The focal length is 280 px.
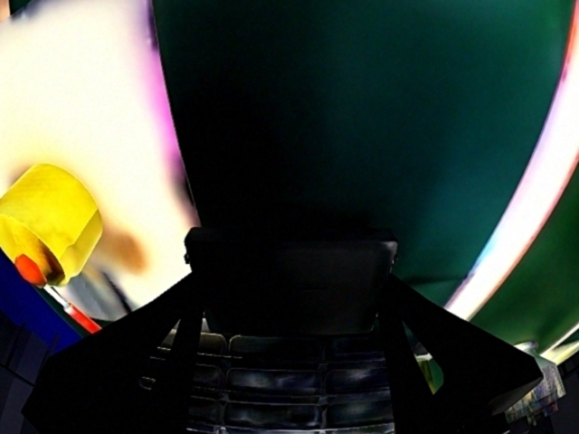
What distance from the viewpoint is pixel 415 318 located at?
8.0 centimetres

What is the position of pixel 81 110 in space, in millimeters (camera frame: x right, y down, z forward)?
(-89, -45, 92)

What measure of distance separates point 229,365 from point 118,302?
0.345 feet

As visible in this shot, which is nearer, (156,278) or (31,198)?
(31,198)

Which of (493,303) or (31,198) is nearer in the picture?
(31,198)

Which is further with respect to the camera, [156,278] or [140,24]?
[156,278]

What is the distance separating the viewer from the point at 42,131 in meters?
0.10

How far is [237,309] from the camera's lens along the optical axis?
11.5 cm

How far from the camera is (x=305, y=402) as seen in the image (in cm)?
18.4

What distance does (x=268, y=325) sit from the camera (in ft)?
0.40

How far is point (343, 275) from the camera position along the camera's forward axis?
10.4 centimetres

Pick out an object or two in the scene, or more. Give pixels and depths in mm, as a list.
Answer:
- red handled brush (27, 268): 90 mm

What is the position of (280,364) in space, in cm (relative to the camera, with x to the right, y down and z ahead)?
(-0.7, 11.5, 19.9)

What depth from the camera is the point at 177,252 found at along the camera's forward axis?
0.15 metres

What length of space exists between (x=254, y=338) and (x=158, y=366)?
0.08 meters

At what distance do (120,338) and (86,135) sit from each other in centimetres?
9.2

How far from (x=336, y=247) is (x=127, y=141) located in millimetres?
96

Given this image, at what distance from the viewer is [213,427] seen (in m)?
0.16
